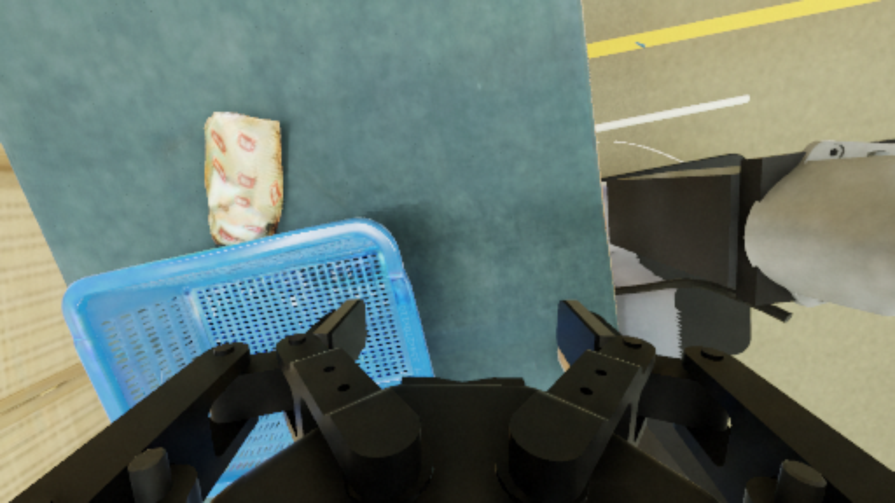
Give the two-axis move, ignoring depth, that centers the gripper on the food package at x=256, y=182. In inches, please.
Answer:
Move the gripper 9 inches to the left and 3 inches up.
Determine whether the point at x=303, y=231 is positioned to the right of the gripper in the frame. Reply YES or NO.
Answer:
NO
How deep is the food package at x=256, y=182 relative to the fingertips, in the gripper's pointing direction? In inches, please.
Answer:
The food package at x=256, y=182: 9 inches.
